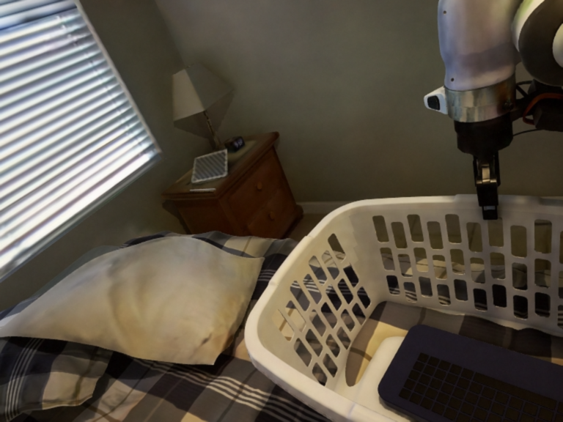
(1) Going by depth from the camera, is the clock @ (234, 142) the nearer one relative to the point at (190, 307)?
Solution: No.
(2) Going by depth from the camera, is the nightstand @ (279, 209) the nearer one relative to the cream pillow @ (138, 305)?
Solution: No.
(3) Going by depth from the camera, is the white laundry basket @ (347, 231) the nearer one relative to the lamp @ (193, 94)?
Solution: Yes.
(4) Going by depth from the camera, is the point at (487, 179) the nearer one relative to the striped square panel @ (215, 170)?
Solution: Yes.
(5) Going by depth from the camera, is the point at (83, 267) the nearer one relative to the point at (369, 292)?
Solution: No.
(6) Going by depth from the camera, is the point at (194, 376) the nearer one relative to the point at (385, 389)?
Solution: No.
